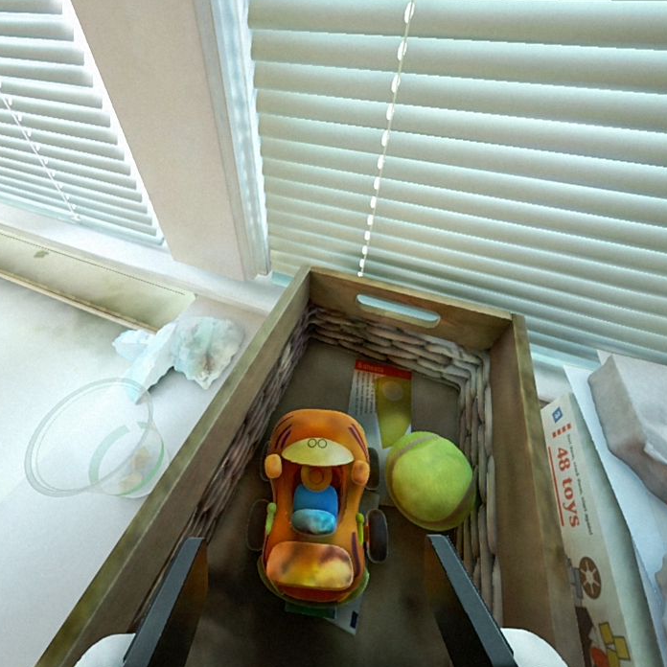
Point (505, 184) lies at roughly 23.1cm from the camera.
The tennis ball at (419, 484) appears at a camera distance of 21.8cm.
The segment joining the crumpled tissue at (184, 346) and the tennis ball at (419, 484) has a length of 30.6cm.
